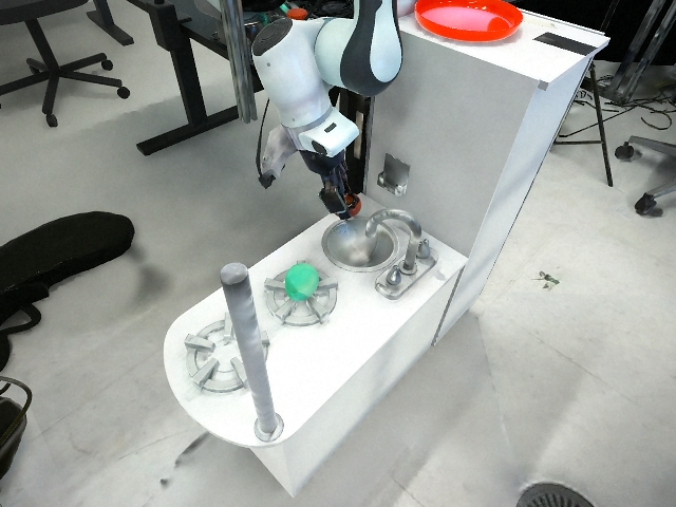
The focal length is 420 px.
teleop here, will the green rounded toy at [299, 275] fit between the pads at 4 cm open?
Nope.
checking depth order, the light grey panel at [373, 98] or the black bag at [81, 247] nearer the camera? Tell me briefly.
The light grey panel, by the look of it.
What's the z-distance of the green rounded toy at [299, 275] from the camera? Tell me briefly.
About 73.3 cm.
